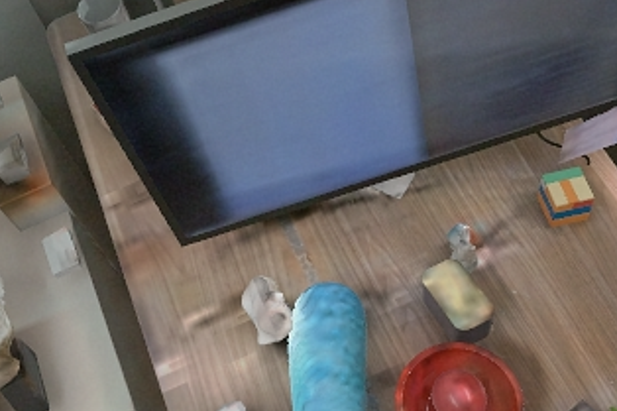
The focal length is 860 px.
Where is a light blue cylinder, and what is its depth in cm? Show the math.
Location: (340, 376)
Edges: (291, 393), (365, 391)
Span in the image = sqrt((365 - 291)^2 + (393 - 391)^2) = 74 px
Actual span: about 9.6 cm
Distance from the camera = focal length * actual span / span in the image = 860 * 9.6 / 74 = 111.6 cm
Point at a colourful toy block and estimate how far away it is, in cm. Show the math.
Location: (559, 197)
Edges: (540, 202), (591, 191)
Span in the image = sqrt((591 - 540)^2 + (202 - 191)^2) = 52 px
Actual span: about 7.2 cm
Distance from the camera = focal length * actual span / span in the image = 860 * 7.2 / 52 = 119.1 cm
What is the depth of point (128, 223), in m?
1.361
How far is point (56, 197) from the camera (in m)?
1.484
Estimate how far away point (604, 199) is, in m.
1.239
